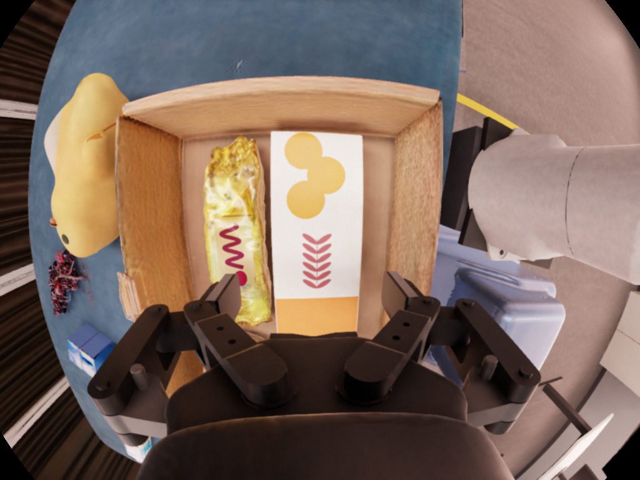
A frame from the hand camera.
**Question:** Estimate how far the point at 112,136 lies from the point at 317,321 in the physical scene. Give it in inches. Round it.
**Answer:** They're about 12 in apart.

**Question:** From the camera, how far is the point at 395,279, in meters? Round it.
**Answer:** The depth is 0.13 m.

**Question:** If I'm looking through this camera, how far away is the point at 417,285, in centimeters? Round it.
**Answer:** The camera is 21 cm from the point at 417,285.

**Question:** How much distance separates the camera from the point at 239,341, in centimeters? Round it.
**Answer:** 7 cm or so.

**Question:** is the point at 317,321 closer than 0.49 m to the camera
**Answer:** Yes

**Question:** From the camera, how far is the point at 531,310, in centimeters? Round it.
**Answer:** Roughly 30 cm.

